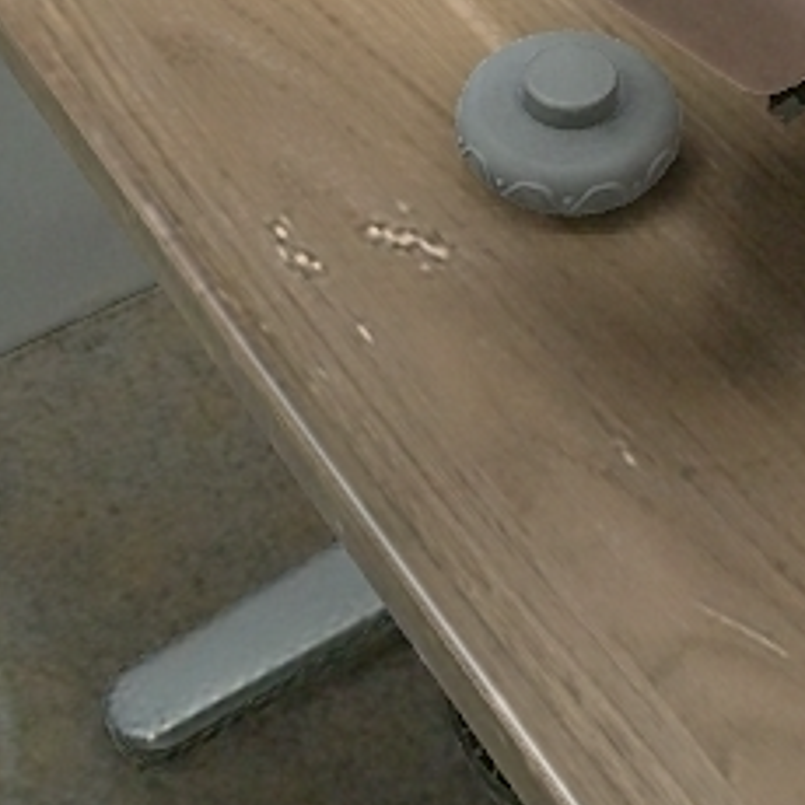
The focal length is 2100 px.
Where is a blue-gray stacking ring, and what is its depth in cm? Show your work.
Pixel: (558, 113)
Opposite edges: (455, 122), (682, 122)
Apparent size = 682 - 455 = 227 px
Actual size ≈ 5.9 cm
Distance = focal length * actual size / apparent size = 2100 * 5.9 / 227 = 54.6 cm
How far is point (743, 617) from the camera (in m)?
0.46
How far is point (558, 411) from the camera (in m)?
0.50
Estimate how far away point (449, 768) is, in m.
1.37
